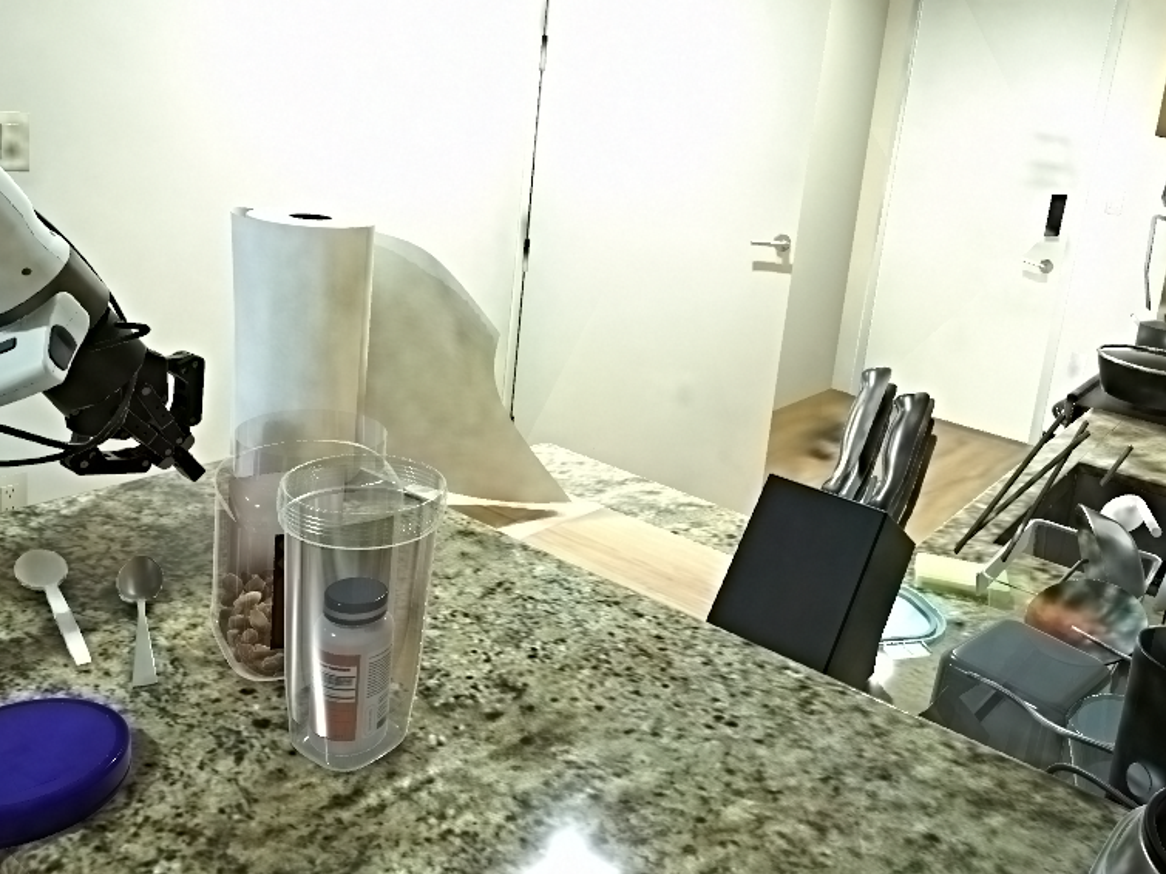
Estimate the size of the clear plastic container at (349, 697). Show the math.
Actual size ≈ 19.6 cm
Edges: (319, 764), (369, 454)
Apparent size = √((369 − 319)² + (764 − 454)²) = 314 px
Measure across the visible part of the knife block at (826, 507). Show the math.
Actual size ≈ 16.3 cm
Edges: (766, 481), (915, 546)
Apparent size = √((915 − 766)² + (546 − 481)²) = 163 px
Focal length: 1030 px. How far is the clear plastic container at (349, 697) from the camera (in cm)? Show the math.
Depth = focal length × actual size ÷ apparent size = 1030 × 19.6 ÷ 314 = 64.3 cm
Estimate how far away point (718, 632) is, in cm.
89.6
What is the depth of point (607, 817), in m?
0.653
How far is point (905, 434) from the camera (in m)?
0.975
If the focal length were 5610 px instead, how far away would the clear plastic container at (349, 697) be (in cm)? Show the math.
Depth = focal length × actual size ÷ apparent size = 5610 × 19.6 ÷ 314 = 350.2 cm
